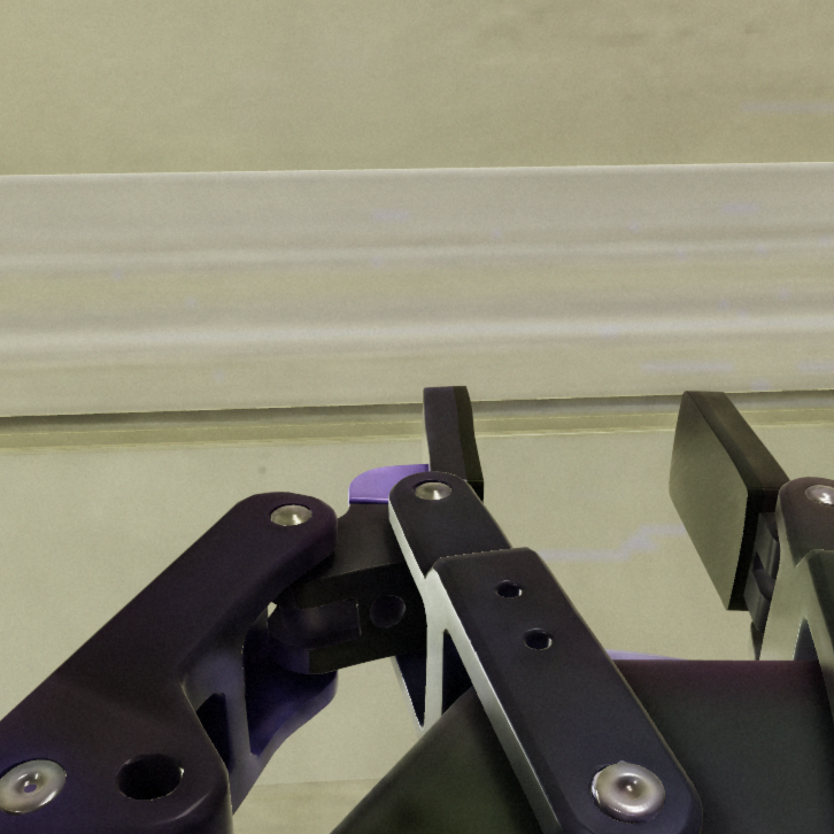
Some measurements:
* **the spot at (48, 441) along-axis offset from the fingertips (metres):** 0.130
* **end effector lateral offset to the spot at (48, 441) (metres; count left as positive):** 0.148
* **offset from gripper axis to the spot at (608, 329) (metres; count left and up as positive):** -0.028, -0.014
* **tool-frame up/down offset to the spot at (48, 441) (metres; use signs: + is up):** -0.060
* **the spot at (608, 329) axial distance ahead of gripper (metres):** 0.104
